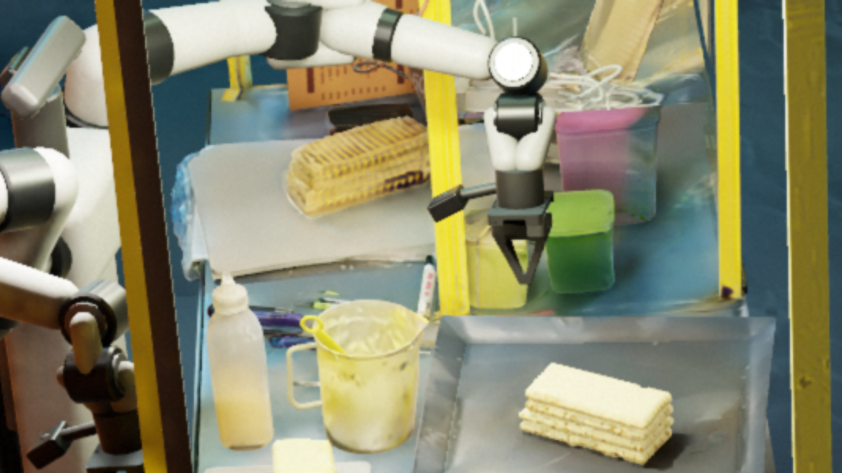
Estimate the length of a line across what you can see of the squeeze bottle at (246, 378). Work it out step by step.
Physical size: about 6.9 cm
Edge pixels: (211, 382), (267, 376)
Size in the image = sqrt((267 - 211)^2 + (382 - 376)^2) = 56 px
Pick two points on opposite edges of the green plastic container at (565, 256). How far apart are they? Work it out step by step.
Physical size: about 8.5 cm
Edge pixels: (547, 267), (613, 257)
Size in the image = sqrt((613 - 547)^2 + (267 - 257)^2) = 67 px
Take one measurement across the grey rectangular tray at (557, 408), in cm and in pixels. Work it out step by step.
Physical size: about 39.9 cm
Edge pixels: (422, 408), (767, 410)
Size in the image = sqrt((767 - 422)^2 + (410 - 408)^2) = 345 px
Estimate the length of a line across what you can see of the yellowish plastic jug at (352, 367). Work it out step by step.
Physical size: about 18.7 cm
Edge pixels: (341, 450), (362, 299)
Size in the image = sqrt((362 - 341)^2 + (450 - 299)^2) = 152 px
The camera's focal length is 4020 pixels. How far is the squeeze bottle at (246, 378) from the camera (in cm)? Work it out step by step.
Depth = focal length * physical size / size in the image = 4020 * 6.9 / 56 = 495.3 cm
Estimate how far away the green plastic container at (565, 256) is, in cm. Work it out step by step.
Depth = focal length * physical size / size in the image = 4020 * 8.5 / 67 = 510.0 cm
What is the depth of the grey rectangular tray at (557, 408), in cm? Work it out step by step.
Depth = focal length * physical size / size in the image = 4020 * 39.9 / 345 = 464.9 cm
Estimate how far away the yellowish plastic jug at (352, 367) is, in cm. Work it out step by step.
Depth = focal length * physical size / size in the image = 4020 * 18.7 / 152 = 494.6 cm
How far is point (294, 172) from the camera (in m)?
5.339
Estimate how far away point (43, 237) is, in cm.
440.6
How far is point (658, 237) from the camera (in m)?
5.257
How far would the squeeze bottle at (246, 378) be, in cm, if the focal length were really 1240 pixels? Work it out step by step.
Depth = focal length * physical size / size in the image = 1240 * 6.9 / 56 = 152.8 cm
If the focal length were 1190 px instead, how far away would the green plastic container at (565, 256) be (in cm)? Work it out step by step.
Depth = focal length * physical size / size in the image = 1190 * 8.5 / 67 = 151.0 cm
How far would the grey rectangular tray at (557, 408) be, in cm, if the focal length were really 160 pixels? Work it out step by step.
Depth = focal length * physical size / size in the image = 160 * 39.9 / 345 = 18.5 cm
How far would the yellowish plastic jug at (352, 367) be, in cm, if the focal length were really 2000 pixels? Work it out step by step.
Depth = focal length * physical size / size in the image = 2000 * 18.7 / 152 = 246.1 cm
